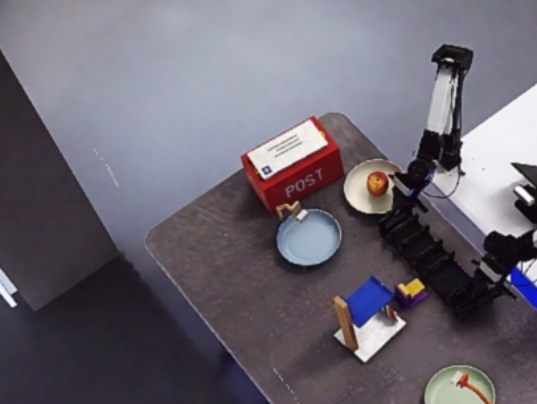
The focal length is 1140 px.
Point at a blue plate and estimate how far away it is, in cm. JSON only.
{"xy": [299, 237], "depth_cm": 346.0}
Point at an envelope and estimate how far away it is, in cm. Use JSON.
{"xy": [261, 158], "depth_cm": 342.1}
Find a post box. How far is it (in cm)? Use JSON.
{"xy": [279, 186], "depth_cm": 341.2}
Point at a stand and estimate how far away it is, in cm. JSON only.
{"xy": [356, 315], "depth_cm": 314.9}
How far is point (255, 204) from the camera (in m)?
3.54
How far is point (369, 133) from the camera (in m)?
4.54
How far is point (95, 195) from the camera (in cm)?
453.7
